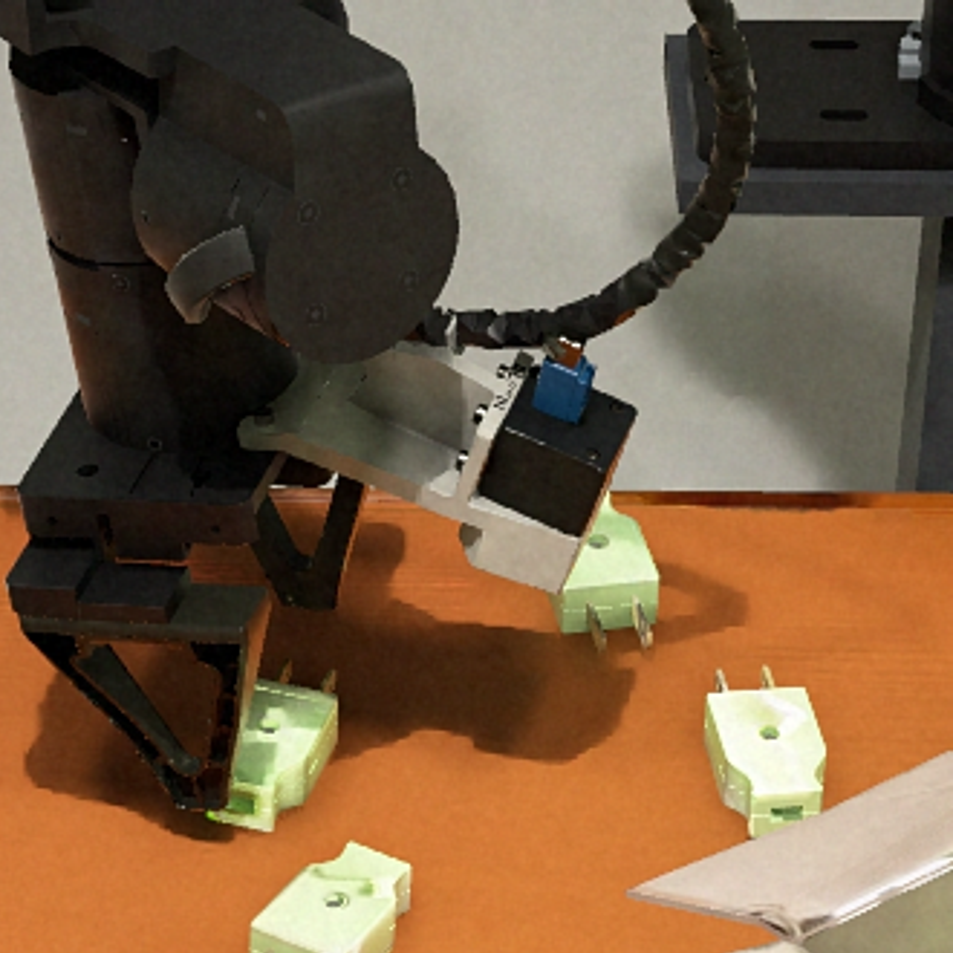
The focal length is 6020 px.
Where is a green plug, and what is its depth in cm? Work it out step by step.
Pixel: (766, 749)
Opposite edges: (710, 763), (816, 727)
Apparent size = √((816 - 710)² + (763 - 727)²) = 112 px
Real size ≈ 3.0 cm
Depth = focal length · real size / apparent size = 6020 · 3.0 / 112 = 161.2 cm
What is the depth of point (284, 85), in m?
1.414
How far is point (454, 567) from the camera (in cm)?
168.1
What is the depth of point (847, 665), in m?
1.647
